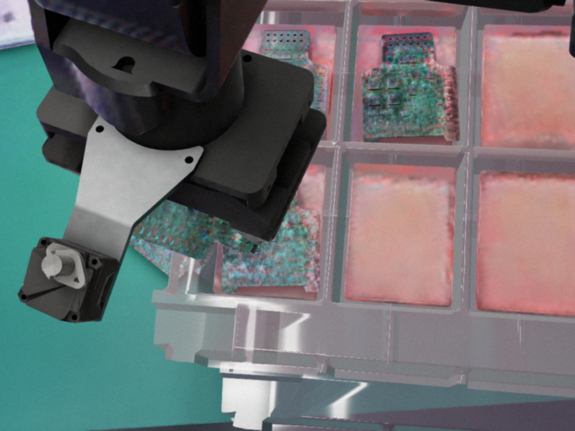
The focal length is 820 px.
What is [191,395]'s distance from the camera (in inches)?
19.46

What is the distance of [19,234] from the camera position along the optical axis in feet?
1.757

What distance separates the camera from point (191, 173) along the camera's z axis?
32.2cm

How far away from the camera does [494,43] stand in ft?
1.593

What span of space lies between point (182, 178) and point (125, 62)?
5.1cm

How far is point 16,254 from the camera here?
53.2cm

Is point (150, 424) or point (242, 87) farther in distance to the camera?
point (150, 424)

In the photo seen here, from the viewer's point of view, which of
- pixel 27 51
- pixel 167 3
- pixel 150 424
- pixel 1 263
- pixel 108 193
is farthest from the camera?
pixel 27 51

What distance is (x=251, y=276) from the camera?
457 mm

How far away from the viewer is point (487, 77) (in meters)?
0.480

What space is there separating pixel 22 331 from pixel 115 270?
0.238m

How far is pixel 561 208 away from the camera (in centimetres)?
45.5

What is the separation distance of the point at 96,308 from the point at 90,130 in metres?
0.075

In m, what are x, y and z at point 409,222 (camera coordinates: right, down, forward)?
(0.068, 0.004, 0.462)

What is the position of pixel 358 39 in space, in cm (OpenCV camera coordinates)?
(4.3, -10.6, 49.7)

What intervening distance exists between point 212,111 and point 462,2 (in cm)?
15.2

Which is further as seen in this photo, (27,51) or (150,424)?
(27,51)

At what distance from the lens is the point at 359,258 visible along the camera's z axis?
1.508 ft

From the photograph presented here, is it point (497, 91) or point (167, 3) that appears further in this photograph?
point (497, 91)

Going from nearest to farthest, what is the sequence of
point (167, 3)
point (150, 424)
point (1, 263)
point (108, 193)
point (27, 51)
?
1. point (167, 3)
2. point (108, 193)
3. point (150, 424)
4. point (1, 263)
5. point (27, 51)

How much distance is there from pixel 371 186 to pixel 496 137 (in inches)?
2.99

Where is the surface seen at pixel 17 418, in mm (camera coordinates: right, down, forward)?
(-166, 125, 502)

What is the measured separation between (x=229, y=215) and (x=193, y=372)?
18.5 cm
